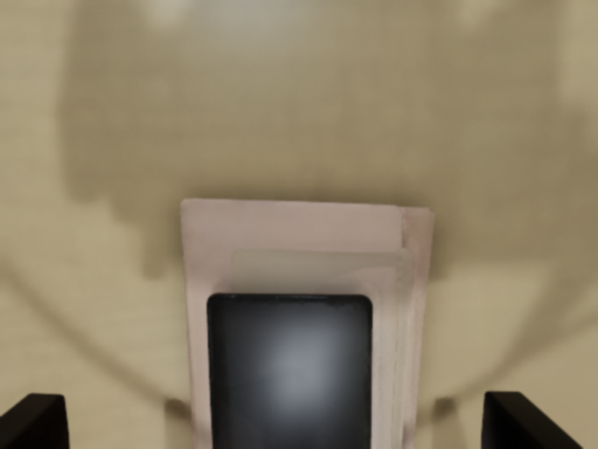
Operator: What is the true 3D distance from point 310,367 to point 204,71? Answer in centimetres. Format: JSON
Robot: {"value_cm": 9.8}
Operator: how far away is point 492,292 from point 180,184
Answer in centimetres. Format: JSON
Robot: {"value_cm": 11.2}
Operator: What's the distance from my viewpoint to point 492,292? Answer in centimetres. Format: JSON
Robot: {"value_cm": 12.1}
